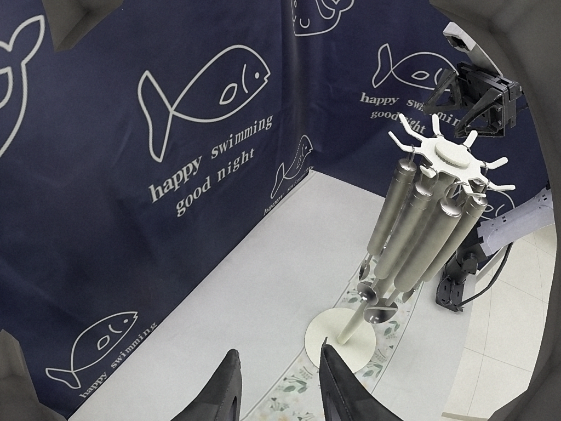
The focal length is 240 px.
Does the hanging kitchen utensil at (x=403, y=176) appear deeper in the image than the spot at (x=396, y=405)?

No.

Order the spot at (x=471, y=371) and the steel scoop at (x=435, y=225) by distance to the camera: which is closest?

The steel scoop at (x=435, y=225).

So how far away from us is the spot at (x=452, y=332) in this picture, in inches?

~15.8 inches.

is the spot at (x=469, y=100) behind the spot at (x=172, y=324) depth-wise

No.

camera to the spot at (x=349, y=336) distance pls
(Unit: inches)

~14.9 inches.

